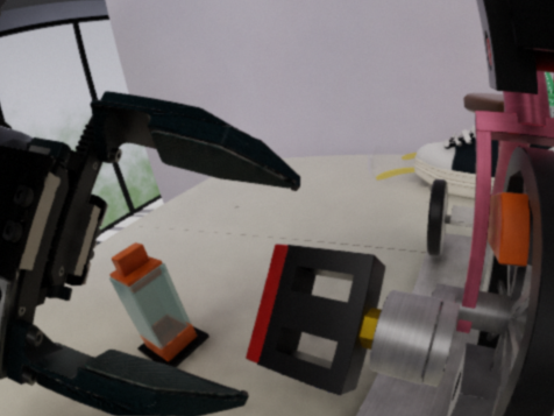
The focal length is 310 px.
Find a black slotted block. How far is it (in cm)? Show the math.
Pixel: (293, 302)
Opposite edges: (300, 381), (335, 250)
Span in pixels = √((335 - 300)² + (381 - 250)²) = 136 px
True span ≈ 4.6 cm
Distance = focal length × true span / span in pixels = 310 × 4.6 / 136 = 10.5 cm
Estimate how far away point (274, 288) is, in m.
0.113
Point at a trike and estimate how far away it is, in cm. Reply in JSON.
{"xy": [446, 406], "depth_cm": 13.4}
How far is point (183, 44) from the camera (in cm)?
73.4
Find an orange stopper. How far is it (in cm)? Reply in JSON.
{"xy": [128, 263], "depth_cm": 20.6}
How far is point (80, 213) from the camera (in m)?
0.107
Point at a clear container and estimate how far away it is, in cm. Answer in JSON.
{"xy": [149, 310], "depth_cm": 21.2}
